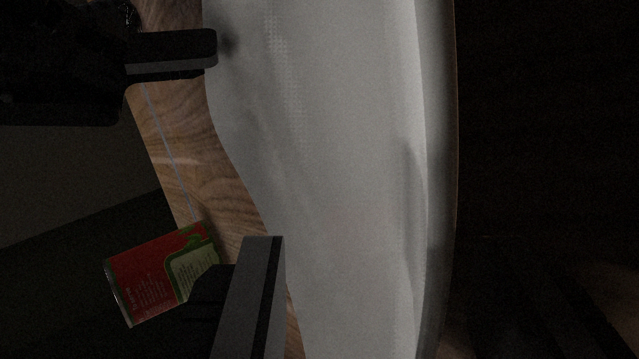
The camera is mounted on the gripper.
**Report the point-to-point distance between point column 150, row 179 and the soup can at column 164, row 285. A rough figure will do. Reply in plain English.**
I'd say 143cm.

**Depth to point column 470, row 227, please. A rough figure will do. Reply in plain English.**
Point column 470, row 227 sits about 15cm away.

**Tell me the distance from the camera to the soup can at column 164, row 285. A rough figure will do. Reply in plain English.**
Somewhere near 50cm.

